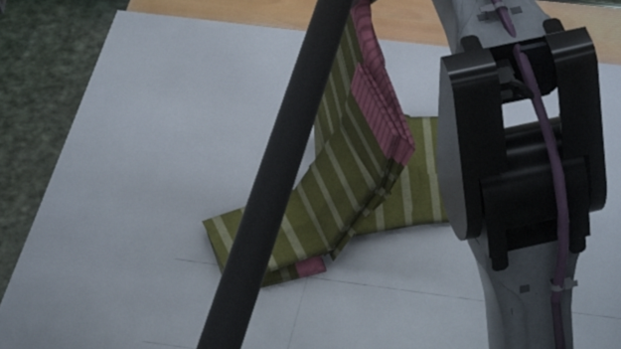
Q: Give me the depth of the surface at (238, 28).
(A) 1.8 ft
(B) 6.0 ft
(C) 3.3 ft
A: (B)
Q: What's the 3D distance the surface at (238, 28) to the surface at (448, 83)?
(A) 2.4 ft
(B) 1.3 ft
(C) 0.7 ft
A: (A)
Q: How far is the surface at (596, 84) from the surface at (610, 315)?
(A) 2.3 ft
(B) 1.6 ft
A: (B)
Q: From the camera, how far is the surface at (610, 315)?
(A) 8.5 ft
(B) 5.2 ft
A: (B)
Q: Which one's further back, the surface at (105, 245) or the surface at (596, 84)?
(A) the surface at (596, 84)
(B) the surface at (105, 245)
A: (B)
